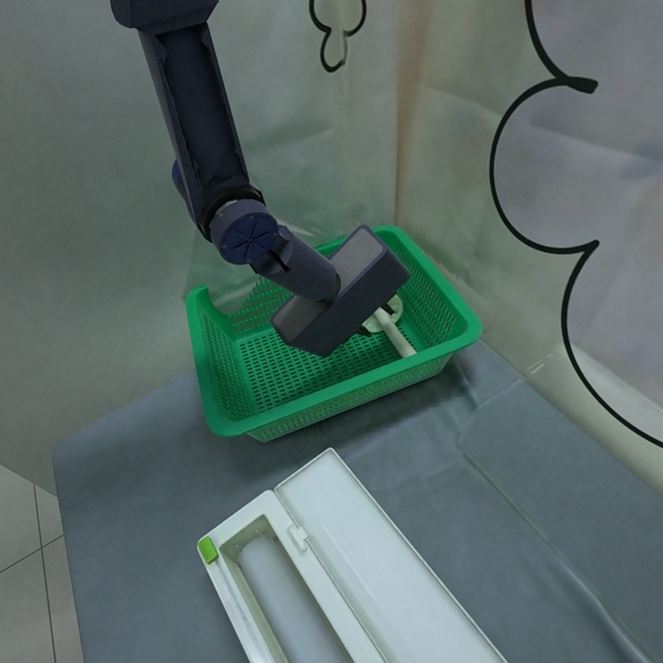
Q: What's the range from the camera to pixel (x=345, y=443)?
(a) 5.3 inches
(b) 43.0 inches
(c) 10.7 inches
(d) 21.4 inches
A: (d)
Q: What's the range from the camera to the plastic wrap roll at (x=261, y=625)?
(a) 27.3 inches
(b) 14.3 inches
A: (b)
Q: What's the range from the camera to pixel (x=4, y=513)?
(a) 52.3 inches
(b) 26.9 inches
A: (a)
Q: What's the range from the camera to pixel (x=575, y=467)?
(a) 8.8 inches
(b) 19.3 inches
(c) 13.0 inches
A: (b)
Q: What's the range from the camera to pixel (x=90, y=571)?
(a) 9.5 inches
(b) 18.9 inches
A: (b)
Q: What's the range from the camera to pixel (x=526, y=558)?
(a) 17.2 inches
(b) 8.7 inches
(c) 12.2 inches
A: (a)
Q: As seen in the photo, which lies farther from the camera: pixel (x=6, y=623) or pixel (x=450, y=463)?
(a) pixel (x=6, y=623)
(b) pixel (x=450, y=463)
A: (a)
